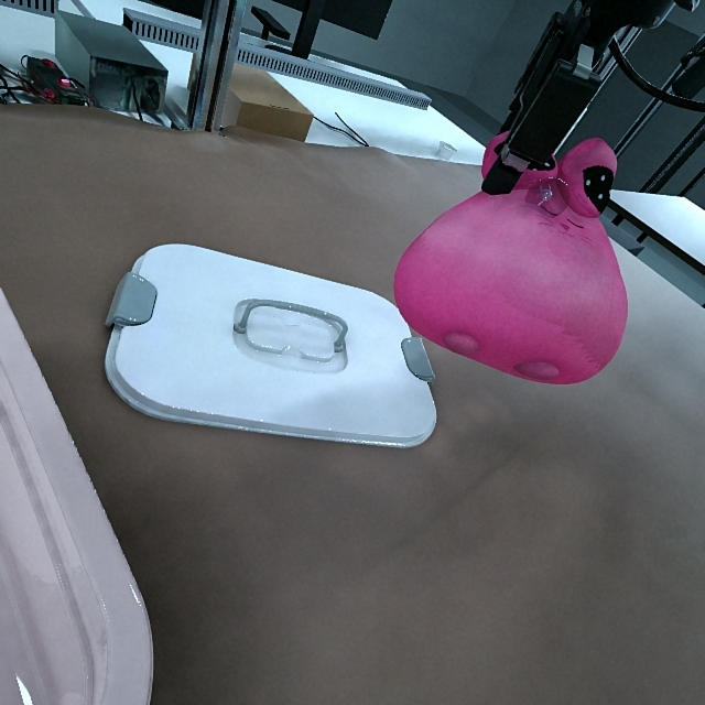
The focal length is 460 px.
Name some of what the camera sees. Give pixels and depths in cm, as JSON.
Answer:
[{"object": "white box lid", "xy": [337, 347], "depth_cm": 50.9}, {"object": "pink plush toy", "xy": [563, 315], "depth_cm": 32.0}]

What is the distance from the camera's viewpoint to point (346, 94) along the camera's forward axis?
1402mm

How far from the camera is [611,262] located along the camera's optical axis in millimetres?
350

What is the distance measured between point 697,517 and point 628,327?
0.475 meters

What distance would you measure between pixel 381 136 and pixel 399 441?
1037 millimetres

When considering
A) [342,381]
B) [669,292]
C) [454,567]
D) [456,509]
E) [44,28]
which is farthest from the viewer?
[669,292]

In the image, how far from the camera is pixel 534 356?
0.342 m

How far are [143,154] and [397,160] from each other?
0.636m

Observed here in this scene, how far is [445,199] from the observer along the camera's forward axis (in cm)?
104.9

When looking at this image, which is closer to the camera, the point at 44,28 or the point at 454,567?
the point at 454,567

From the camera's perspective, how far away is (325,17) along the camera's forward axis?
136.3 centimetres

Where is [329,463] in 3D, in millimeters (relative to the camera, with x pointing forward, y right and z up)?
(410, -20, -99)

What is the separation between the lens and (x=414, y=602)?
0.352m

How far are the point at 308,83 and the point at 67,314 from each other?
117.8cm

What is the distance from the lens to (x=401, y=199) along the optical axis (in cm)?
93.5

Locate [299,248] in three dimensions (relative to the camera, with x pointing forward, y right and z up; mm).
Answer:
(642, -75, 146)

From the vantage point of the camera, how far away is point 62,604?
0.625 ft

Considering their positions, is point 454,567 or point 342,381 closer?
point 454,567
